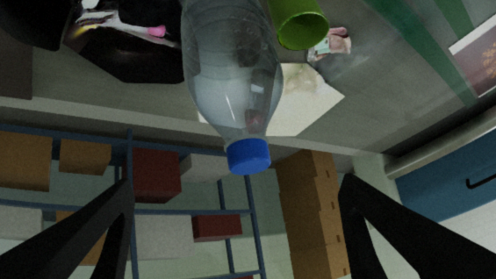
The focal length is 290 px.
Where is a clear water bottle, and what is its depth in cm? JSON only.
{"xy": [232, 97], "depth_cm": 20.0}
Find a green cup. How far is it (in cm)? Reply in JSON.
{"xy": [296, 26], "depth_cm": 38.6}
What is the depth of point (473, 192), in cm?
91.1
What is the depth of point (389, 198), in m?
0.084
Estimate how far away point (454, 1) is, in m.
0.400
